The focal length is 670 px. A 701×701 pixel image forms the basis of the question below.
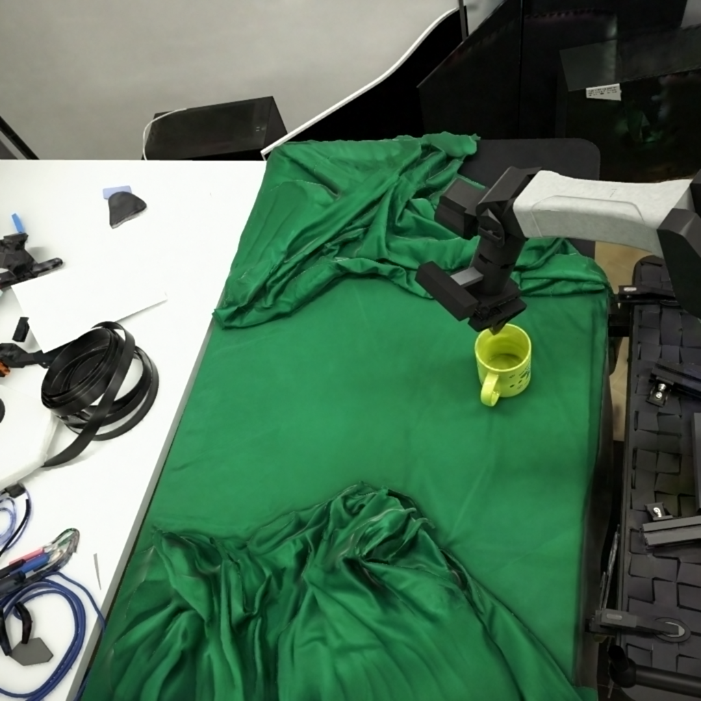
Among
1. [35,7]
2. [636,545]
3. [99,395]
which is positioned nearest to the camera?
[636,545]

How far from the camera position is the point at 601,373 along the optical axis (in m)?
1.083

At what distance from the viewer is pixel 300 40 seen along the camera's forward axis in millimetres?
2065

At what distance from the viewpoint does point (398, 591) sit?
0.880 meters

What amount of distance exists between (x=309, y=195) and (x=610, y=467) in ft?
2.492

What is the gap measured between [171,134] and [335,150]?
81.6cm

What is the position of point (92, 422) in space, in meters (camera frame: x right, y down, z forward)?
(-0.471, 0.130, 1.215)

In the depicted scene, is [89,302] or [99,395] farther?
[89,302]

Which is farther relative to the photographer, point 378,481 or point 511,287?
point 378,481

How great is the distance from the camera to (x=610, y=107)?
187.0 cm

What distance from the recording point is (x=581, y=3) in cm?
185.5

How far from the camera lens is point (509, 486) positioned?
102.1 centimetres

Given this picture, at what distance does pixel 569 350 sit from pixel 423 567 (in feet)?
1.452

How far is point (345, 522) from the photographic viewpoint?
3.262 ft

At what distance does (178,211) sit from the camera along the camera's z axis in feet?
5.000

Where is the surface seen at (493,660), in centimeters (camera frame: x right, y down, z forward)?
(18.5, 40.3, 86.5)

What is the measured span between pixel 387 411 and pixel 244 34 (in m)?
1.472
